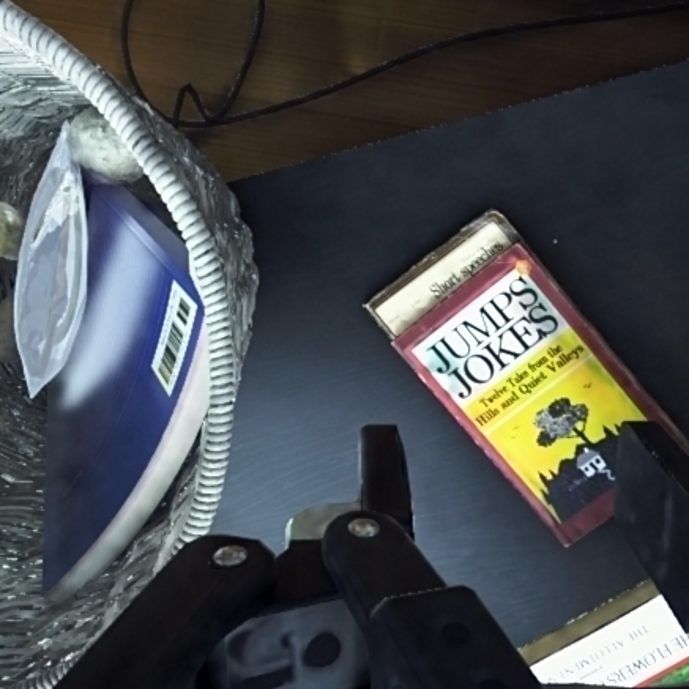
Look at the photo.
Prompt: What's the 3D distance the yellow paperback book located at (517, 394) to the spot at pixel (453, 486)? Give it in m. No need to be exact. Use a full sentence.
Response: A straight line from the yellow paperback book located at (517, 394) to the spot at pixel (453, 486) would be 0.09 m long.

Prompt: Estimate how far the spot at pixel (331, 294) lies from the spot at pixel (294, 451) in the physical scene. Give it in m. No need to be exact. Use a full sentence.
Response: The spot at pixel (294, 451) and the spot at pixel (331, 294) are 0.11 m apart.

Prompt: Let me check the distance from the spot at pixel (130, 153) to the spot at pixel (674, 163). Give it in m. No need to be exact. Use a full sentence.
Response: In the real scene, the spot at pixel (130, 153) and the spot at pixel (674, 163) are separated by 0.33 m, point to point.

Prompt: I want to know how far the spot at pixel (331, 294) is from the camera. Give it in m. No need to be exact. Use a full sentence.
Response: The scene depth at the spot at pixel (331, 294) is 0.56 m.

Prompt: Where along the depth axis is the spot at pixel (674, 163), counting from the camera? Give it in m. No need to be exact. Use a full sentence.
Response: The z-distance from the camera to the spot at pixel (674, 163) is 0.53 m.

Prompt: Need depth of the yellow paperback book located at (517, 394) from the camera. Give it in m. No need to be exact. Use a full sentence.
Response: In camera coordinates, the yellow paperback book located at (517, 394) has a depth of 0.54 m.

